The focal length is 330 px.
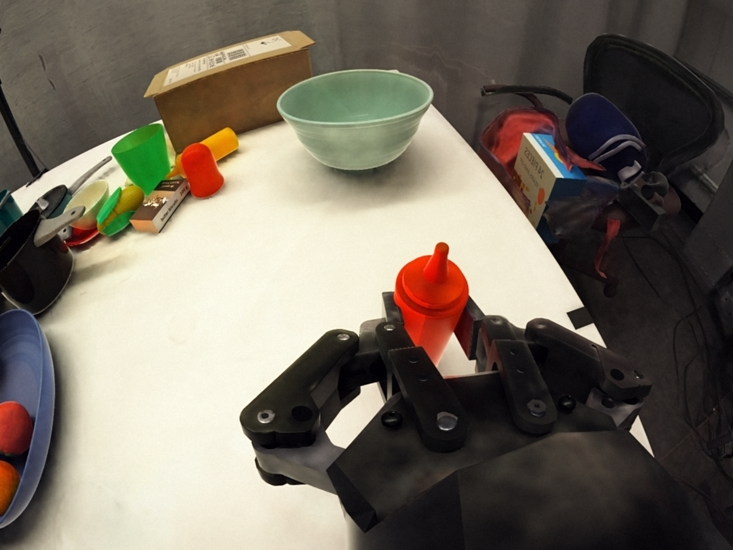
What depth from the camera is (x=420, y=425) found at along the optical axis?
0.07 meters

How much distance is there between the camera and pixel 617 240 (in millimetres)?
1308

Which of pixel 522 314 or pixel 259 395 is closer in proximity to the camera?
pixel 259 395

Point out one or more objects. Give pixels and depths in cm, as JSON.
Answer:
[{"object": "black toy pot", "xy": [35, 277], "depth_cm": 23.7}, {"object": "mint green bowl", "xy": [374, 116], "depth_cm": 39.4}, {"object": "small toy food box", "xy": [158, 208], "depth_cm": 32.4}]

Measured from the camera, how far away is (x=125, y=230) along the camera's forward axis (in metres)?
0.34

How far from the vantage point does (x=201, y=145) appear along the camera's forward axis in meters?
0.33

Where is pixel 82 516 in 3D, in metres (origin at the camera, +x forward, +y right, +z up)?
(0.141, -0.225, -0.191)

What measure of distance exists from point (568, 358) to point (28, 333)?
47.9 cm

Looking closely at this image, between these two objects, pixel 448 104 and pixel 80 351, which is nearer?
pixel 80 351

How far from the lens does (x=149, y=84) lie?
66.5 centimetres

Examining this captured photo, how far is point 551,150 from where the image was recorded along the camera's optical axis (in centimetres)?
60.1

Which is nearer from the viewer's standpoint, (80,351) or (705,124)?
(80,351)

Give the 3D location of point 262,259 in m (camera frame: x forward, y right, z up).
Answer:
(0.292, -0.095, 0.014)

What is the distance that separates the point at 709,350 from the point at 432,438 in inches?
69.77

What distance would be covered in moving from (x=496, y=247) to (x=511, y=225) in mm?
38

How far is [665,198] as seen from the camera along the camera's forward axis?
2.118ft

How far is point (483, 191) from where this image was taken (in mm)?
338

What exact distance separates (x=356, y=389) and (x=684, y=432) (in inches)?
56.49
